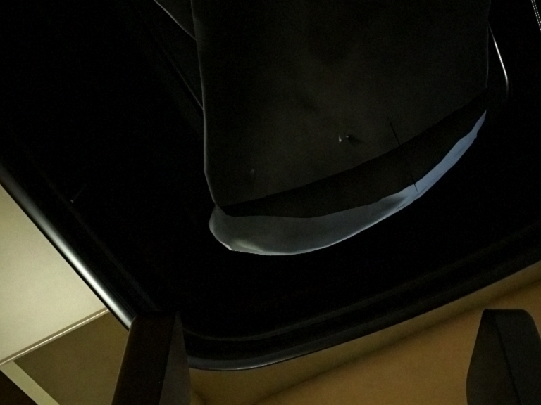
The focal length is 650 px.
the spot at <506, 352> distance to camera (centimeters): 9.1
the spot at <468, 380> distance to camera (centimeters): 11.0
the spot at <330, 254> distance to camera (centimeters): 20.9
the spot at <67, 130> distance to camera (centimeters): 18.5
